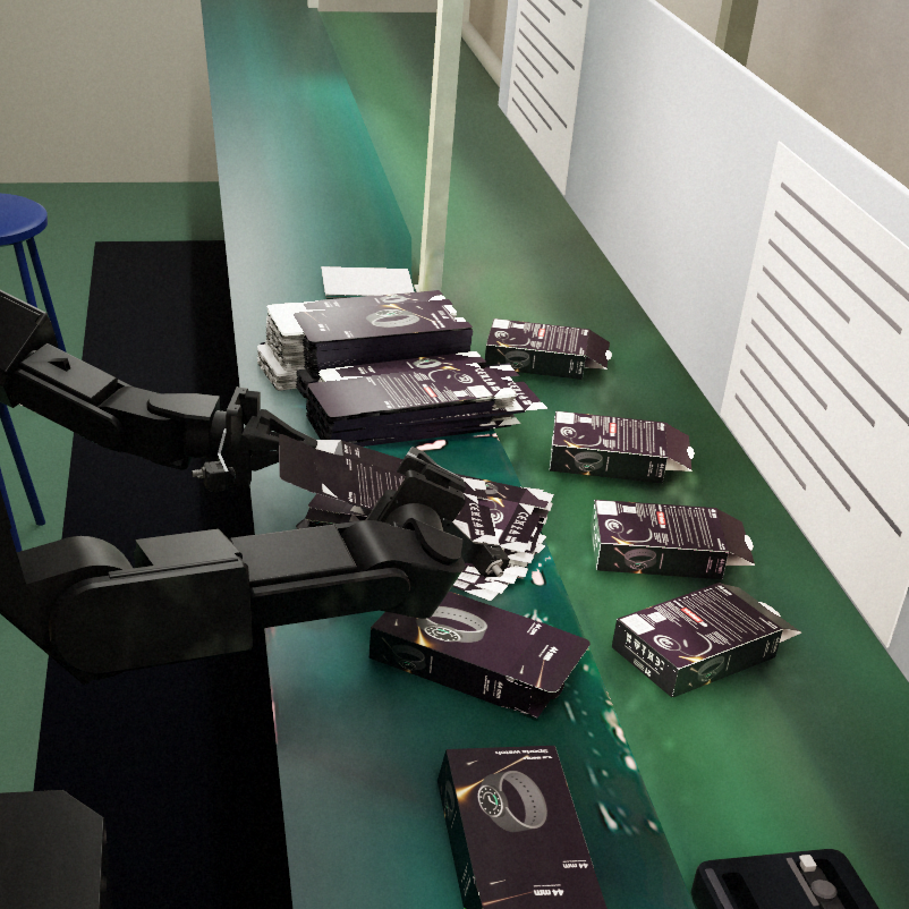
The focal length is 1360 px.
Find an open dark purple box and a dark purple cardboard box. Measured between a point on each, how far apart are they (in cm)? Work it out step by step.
Open dark purple box: at (512, 654), depth ≈ 135.9 cm
Dark purple cardboard box: at (543, 877), depth ≈ 111.4 cm
Gap across the image ≈ 17.0 cm
Depth gap = 135.9 - 111.4 = 24.5 cm
Distance = sqrt(gap across the image^2 + depth gap^2) = sqrt(17.0^2 + 24.5^2) = 29.8 cm
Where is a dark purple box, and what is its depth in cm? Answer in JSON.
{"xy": [696, 659], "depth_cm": 144.1}
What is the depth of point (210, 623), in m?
1.129
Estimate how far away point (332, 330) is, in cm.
188.0
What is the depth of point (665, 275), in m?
1.166
